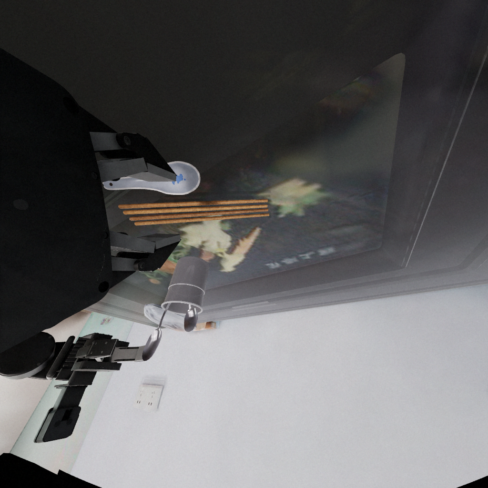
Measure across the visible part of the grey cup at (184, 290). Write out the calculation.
True size: about 13.1 cm
Opposite edges: (181, 314), (189, 255)
Size in the image = sqrt((189 - 181)^2 + (314 - 255)^2) = 60 px
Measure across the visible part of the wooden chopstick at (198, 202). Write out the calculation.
True size: about 23.8 cm
Opposite edges: (118, 206), (267, 200)
Size in the image = sqrt((267 - 118)^2 + (206 - 200)^2) = 149 px
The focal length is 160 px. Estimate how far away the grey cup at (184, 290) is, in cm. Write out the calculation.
Distance from the camera = focal length * true size / size in the image = 160 * 13.1 / 60 = 34.9 cm
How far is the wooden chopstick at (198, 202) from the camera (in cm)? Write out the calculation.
Distance from the camera = focal length * true size / size in the image = 160 * 23.8 / 149 = 25.6 cm
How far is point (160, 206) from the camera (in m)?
0.256
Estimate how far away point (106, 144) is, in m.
0.087
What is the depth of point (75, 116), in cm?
5.7
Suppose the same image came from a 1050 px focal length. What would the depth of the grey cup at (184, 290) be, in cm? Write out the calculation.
Distance from the camera = focal length * true size / size in the image = 1050 * 13.1 / 60 = 229.2 cm
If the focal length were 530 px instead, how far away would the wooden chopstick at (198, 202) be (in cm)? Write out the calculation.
Distance from the camera = focal length * true size / size in the image = 530 * 23.8 / 149 = 84.7 cm
